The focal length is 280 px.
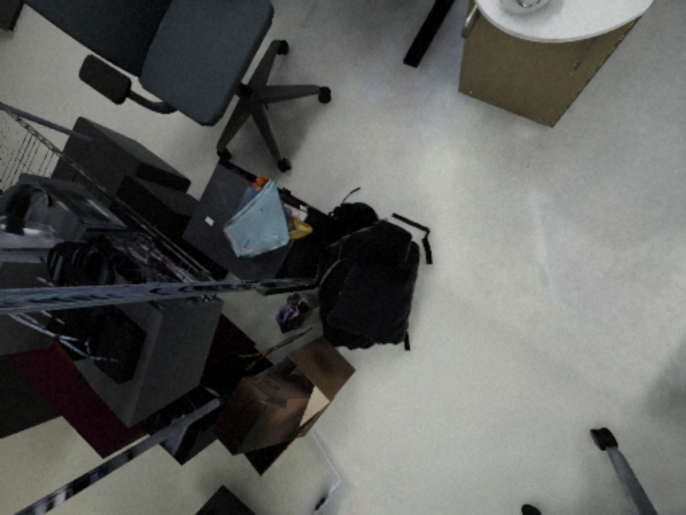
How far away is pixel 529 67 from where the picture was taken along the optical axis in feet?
2.950

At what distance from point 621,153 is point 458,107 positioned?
601mm

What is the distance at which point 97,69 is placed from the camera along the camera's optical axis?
2.997ft

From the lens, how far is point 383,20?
1332mm

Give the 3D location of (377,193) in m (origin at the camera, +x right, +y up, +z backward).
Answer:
(0.156, 0.290, -1.296)

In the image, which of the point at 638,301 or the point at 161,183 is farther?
the point at 161,183

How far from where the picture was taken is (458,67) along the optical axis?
121.6cm

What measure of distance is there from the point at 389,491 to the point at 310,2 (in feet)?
7.704

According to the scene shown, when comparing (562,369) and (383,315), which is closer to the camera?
(383,315)

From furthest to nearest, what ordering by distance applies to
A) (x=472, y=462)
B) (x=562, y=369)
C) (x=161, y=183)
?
(x=161, y=183), (x=472, y=462), (x=562, y=369)

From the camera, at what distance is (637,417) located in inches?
38.23

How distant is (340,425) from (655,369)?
1.181 metres

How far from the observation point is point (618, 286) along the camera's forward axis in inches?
39.63

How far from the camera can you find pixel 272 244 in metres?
0.827

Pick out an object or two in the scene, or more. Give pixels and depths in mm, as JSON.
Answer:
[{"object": "black backpack", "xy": [359, 219], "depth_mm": 1015}, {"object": "folded cloth", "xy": [252, 235], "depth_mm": 850}]

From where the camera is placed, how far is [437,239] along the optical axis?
120.4 cm

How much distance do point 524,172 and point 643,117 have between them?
40.6 centimetres

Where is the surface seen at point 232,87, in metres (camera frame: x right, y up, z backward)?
(-0.389, 0.596, -1.001)
